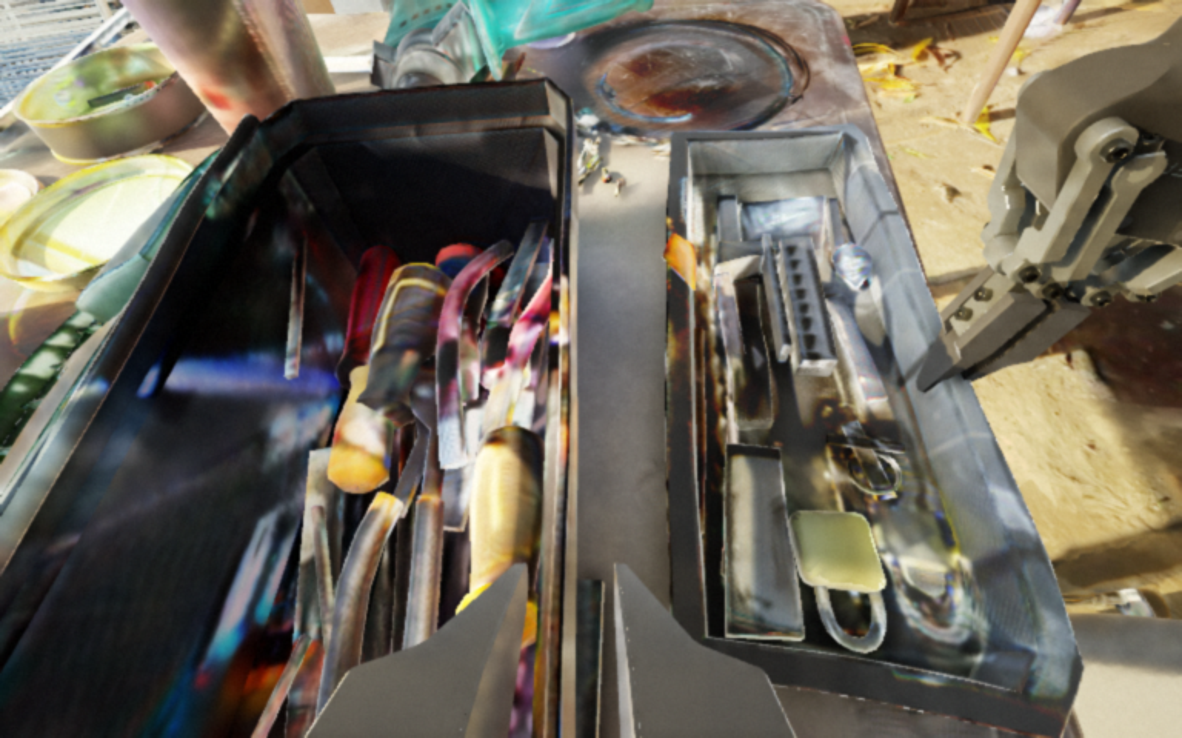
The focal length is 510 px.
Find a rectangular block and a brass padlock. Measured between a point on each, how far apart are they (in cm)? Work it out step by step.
Rectangular block: at (753, 526), depth ≈ 19.8 cm
Brass padlock: at (822, 540), depth ≈ 18.9 cm
Offset across the image ≈ 2.3 cm
Depth offset = 19.8 - 18.9 = 0.9 cm
Straight-line distance = √(offset across the image² + depth offset²) = √(2.3² + 0.9²) = 2.5 cm
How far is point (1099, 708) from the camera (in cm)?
52.8
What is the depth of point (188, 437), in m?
0.175
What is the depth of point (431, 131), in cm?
24.1
